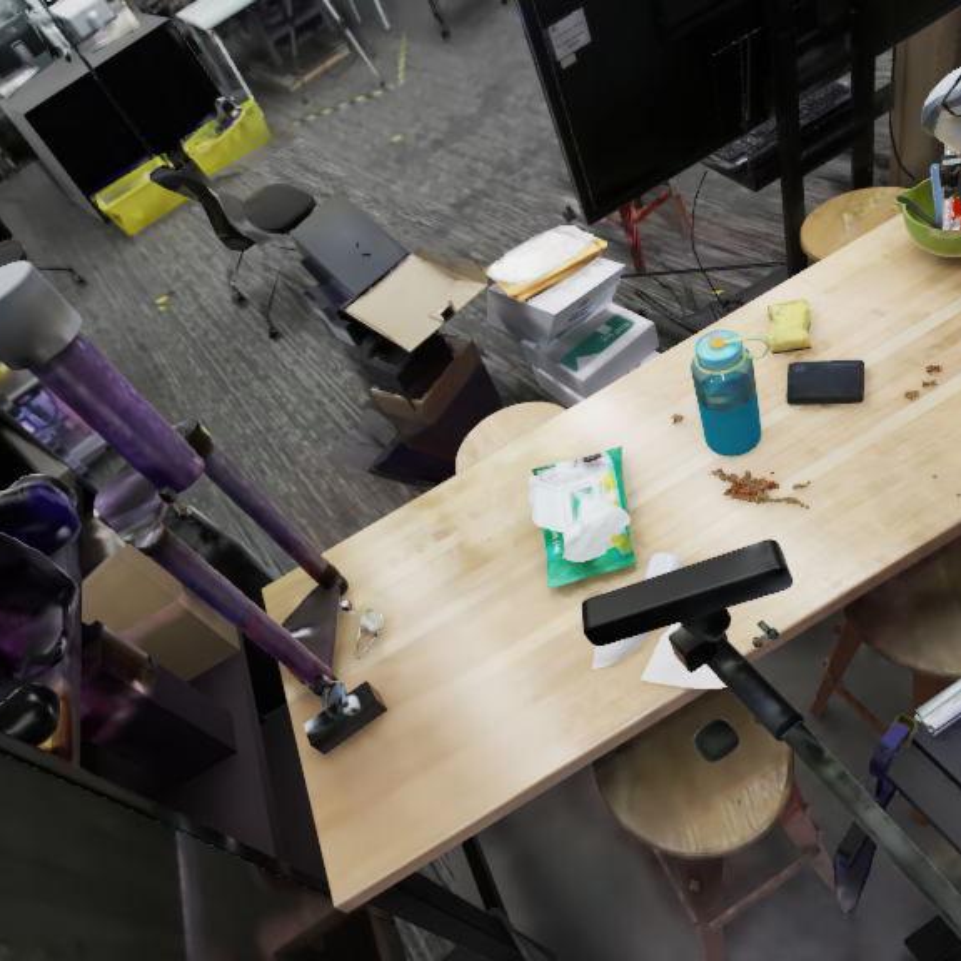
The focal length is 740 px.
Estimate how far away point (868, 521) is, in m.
1.07
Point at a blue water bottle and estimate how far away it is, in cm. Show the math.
Position in the image: (718, 397)
Opposite edges: (696, 391), (757, 397)
Span in pixels = sqrt((757 - 696)^2 + (397 - 391)^2) = 61 px
Actual span ≈ 9.6 cm
Distance = focal length * actual span / span in pixels = 740 * 9.6 / 61 = 116.5 cm
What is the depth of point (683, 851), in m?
1.17
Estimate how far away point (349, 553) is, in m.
1.38
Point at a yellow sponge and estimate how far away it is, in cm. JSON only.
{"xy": [794, 337], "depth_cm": 130.7}
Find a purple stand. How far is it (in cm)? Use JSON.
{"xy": [140, 436], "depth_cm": 84.7}
